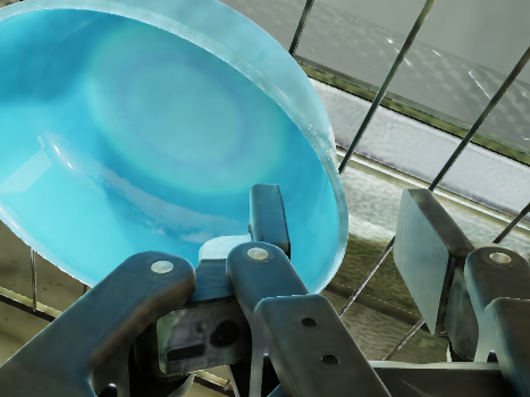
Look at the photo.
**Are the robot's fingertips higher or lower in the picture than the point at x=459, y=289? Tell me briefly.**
The robot's fingertips are higher in the picture.

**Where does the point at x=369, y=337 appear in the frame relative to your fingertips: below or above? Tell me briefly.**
The point at x=369, y=337 appears below the fingertips in the frame.

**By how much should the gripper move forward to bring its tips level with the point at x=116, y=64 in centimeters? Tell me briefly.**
Around 4.1 centimetres to go.

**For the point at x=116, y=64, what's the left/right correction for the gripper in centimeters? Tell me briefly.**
It comes to 6.2 centimetres left.

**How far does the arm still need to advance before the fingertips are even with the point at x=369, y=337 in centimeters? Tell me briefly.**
14.8 centimetres or so.

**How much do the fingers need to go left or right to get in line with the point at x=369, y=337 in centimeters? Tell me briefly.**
That's 5.3 centimetres right.

